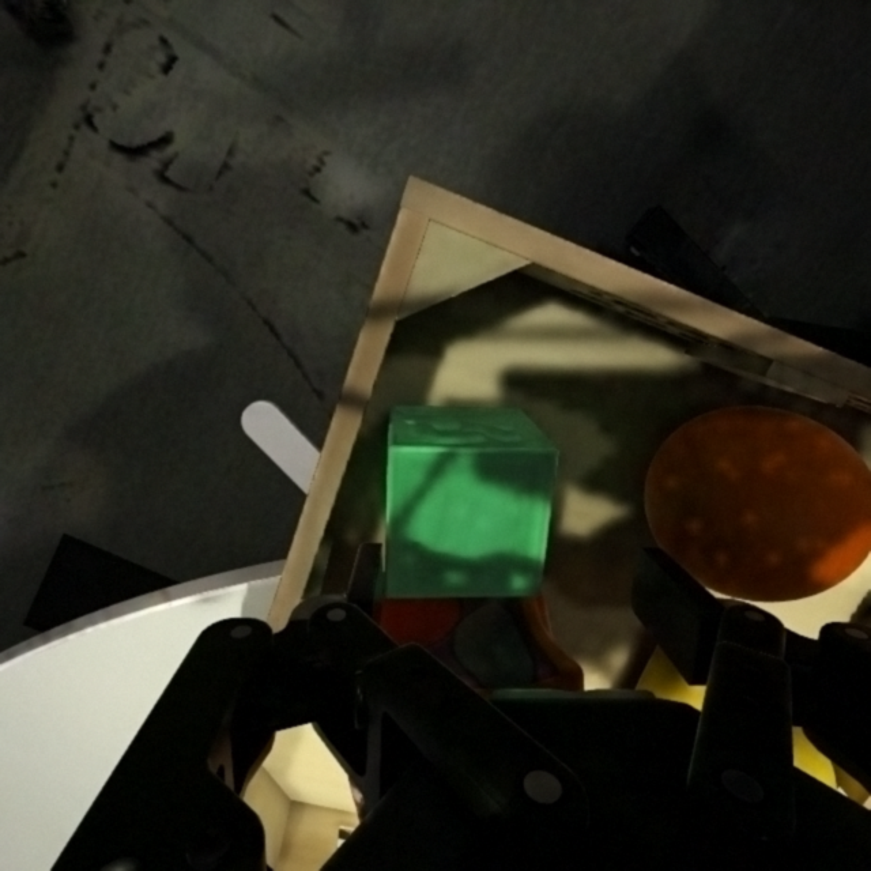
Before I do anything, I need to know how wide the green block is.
~5.3 centimetres
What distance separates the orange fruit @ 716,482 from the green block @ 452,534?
~8.8 centimetres
